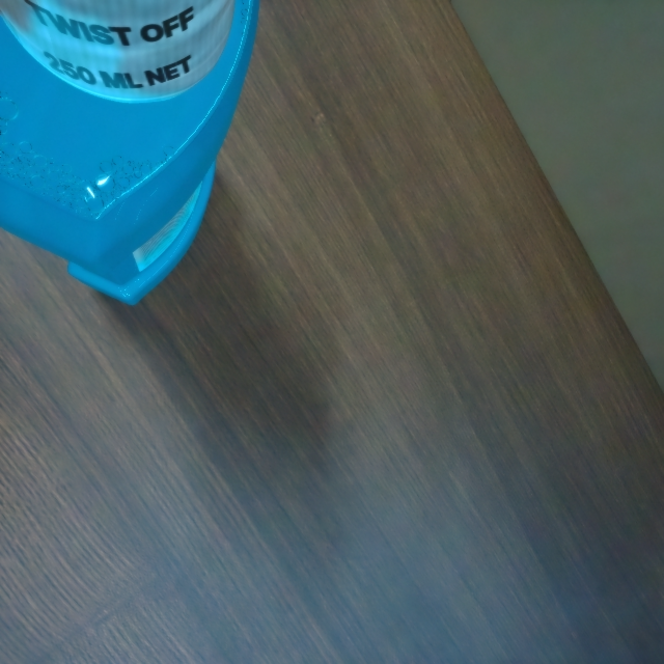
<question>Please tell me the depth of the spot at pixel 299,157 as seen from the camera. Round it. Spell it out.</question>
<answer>Twenty-two centimetres</answer>
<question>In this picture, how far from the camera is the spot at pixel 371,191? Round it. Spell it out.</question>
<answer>Twenty-four centimetres</answer>
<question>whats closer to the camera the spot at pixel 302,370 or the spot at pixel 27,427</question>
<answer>The spot at pixel 27,427</answer>
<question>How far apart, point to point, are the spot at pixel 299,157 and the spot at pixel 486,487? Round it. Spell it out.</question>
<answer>Twenty centimetres</answer>
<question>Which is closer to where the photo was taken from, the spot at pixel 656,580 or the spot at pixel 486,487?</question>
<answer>The spot at pixel 486,487</answer>
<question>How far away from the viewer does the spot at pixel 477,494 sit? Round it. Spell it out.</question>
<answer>Twenty-six centimetres</answer>
